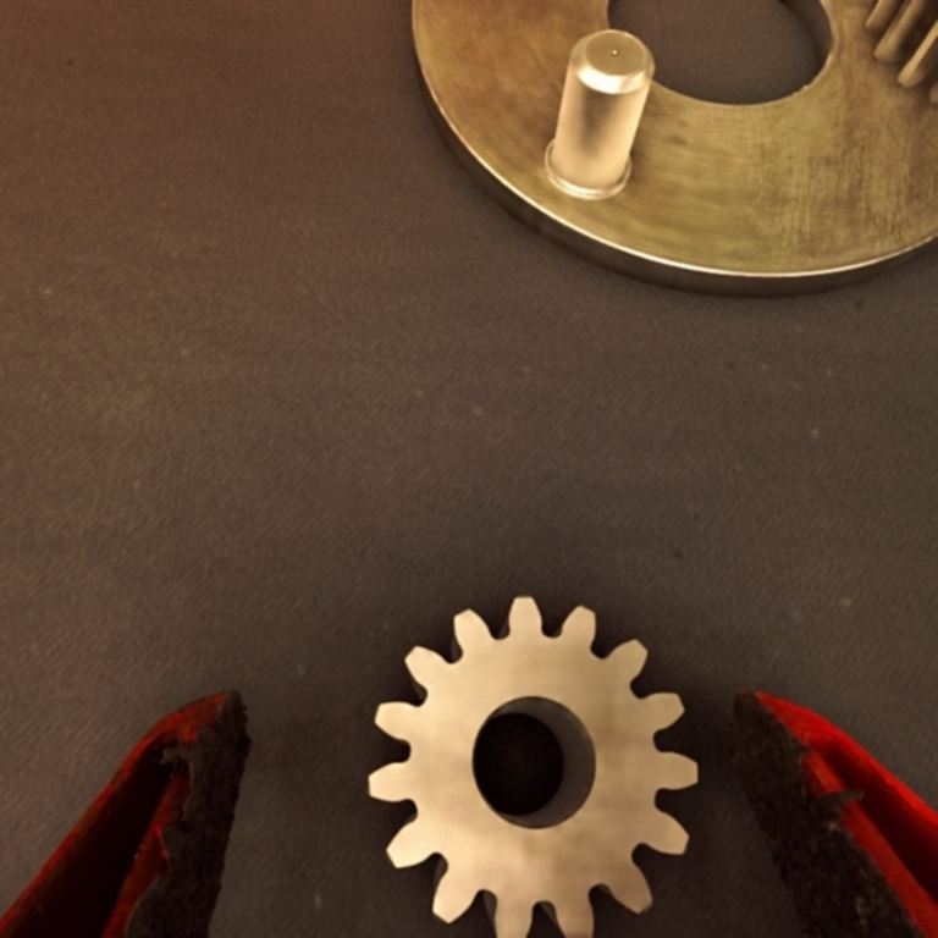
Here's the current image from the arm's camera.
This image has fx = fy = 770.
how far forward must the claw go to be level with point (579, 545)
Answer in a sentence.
Depth-wise, along the approach, point (579, 545) lies in front of the fingers by 3.9 cm.
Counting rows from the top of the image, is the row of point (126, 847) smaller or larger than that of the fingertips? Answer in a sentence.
The row number is larger for point (126, 847).
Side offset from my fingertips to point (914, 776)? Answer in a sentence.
The lateral offset of point (914, 776) from the gripper fingertips is 6.8 cm right.
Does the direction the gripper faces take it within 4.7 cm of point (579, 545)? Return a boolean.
True
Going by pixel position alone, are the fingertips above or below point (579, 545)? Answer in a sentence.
The fingertips appear below point (579, 545) in the image.
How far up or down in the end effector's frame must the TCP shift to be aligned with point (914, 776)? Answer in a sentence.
The up/down offset of point (914, 776) from the tool axis, in the end effector's frame, is 2.1 cm down.
